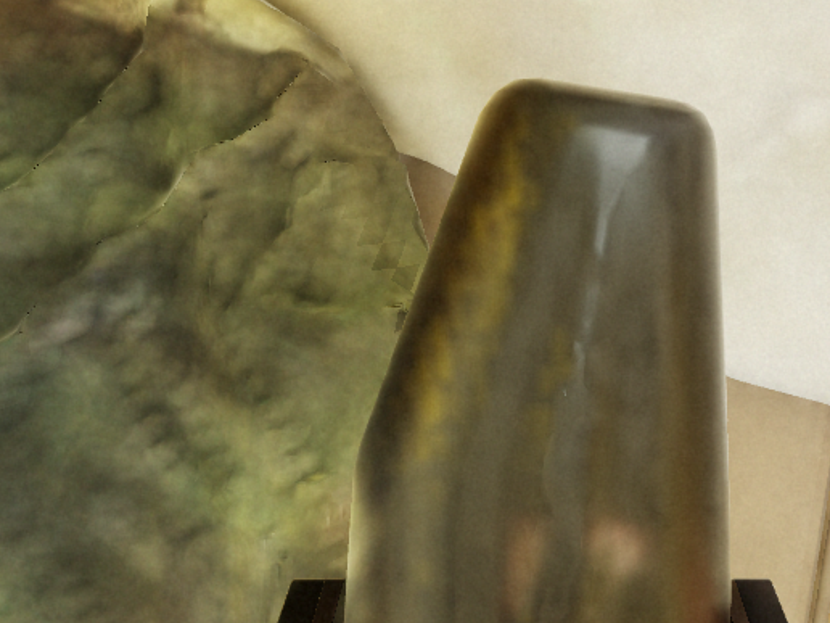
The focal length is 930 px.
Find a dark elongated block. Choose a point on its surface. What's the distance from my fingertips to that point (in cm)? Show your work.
Where the fingertips would meet: at (530, 614), depth: about 14.4 cm
Dark elongated block: at (538, 403), depth: about 11.7 cm
Forward = object depth - fingertip depth = 11.7 - 14.4 = -2.7 cm
Right of the fingertips: about 0.1 cm
Down from the fingertips: about -3.3 cm
Total distance = sqrt(forward^2 + right^2 + down^2) = sqrt((-2.7)^2 + 0.1^2 + (-3.3)^2) = 4.3 cm
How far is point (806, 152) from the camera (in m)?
0.313
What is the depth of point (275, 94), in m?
0.327
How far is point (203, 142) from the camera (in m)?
0.320
